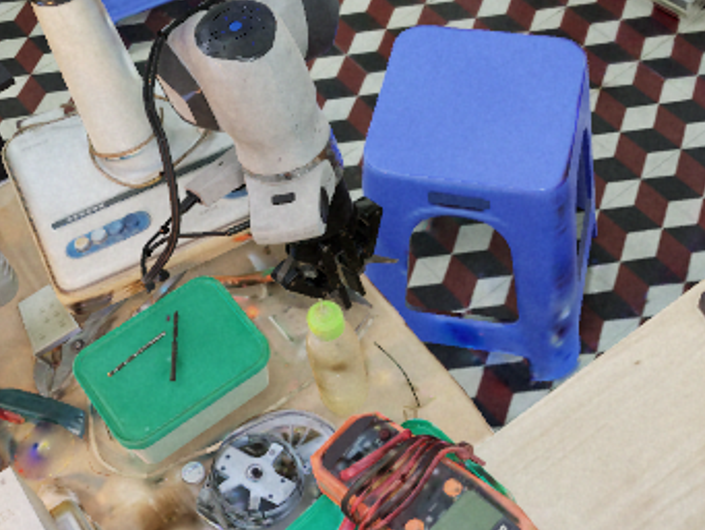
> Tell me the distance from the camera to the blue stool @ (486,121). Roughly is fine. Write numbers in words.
one hundred forty-seven centimetres
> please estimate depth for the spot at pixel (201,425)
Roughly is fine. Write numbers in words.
one hundred eight centimetres
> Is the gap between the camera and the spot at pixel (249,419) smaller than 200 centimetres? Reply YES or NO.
YES
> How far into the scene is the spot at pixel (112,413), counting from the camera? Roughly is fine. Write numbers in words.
one hundred four centimetres
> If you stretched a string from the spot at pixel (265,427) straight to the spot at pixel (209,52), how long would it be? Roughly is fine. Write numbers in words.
thirty-seven centimetres
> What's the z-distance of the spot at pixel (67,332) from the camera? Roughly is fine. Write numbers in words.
one hundred fifteen centimetres
